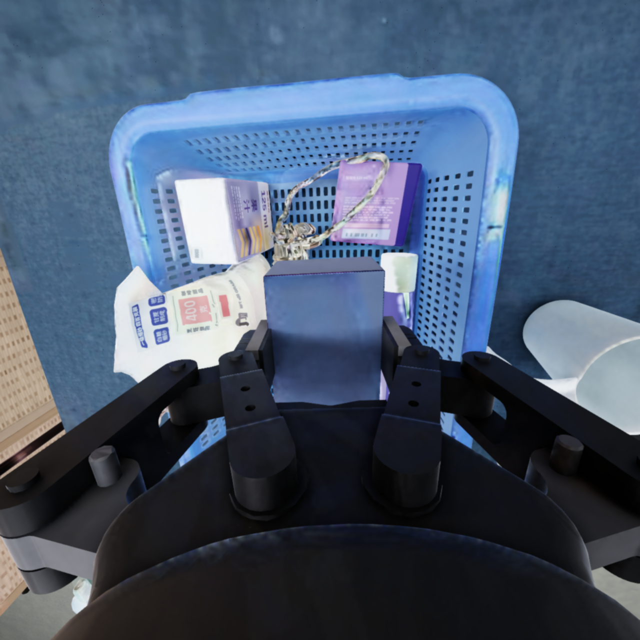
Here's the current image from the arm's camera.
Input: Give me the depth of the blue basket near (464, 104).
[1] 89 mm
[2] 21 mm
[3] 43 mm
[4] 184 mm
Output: [4] 184 mm
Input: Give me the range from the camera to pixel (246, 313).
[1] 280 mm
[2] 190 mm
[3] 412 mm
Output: [1] 280 mm
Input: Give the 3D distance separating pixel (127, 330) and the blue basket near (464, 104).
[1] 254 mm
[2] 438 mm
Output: [1] 254 mm
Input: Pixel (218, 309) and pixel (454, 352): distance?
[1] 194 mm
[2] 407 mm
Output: [1] 194 mm
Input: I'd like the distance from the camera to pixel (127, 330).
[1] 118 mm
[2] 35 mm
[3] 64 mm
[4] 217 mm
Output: [4] 217 mm
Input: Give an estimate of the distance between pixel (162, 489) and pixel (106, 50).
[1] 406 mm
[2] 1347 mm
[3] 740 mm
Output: [1] 406 mm
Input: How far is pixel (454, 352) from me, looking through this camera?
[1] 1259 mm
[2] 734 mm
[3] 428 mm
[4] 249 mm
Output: [4] 249 mm
